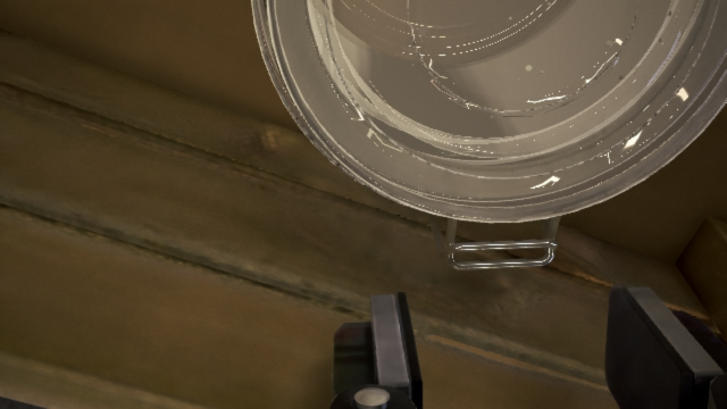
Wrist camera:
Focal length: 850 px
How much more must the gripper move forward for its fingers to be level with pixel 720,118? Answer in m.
0.116
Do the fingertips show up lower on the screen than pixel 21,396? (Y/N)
N
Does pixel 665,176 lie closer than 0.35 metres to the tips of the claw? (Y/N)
Y
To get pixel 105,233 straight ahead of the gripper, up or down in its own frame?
up
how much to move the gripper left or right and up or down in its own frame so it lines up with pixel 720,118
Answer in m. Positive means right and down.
(0.091, -0.019)
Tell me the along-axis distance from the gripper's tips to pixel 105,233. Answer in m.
0.031
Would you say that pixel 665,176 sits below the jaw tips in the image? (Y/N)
N
